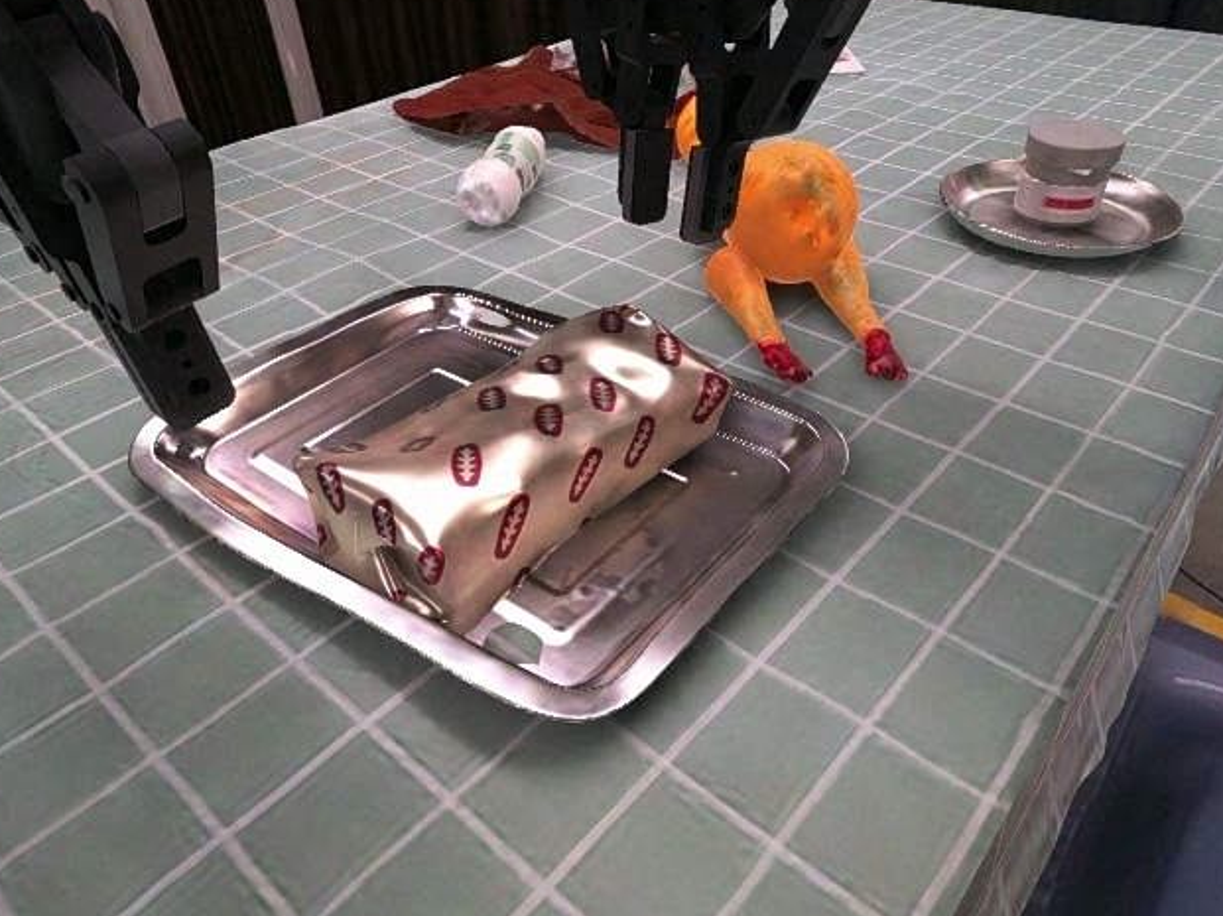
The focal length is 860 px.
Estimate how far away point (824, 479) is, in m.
0.318
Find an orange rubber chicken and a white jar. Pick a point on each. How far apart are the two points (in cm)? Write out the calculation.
Orange rubber chicken: pixel (778, 196), depth ~ 42.1 cm
White jar: pixel (1042, 203), depth ~ 50.8 cm
Gap in the image plane ~ 17.4 cm
Depth gap = 50.8 - 42.1 = 8.7 cm
Total distance = sqrt(gap in the image plane**2 + depth gap**2) = sqrt(17.4**2 + 8.7**2) = 19.5 cm
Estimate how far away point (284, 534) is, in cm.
31.7
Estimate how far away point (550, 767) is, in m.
0.247
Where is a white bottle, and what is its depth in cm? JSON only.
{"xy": [509, 154], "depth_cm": 54.5}
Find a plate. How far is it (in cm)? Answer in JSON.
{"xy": [985, 209], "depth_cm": 53.9}
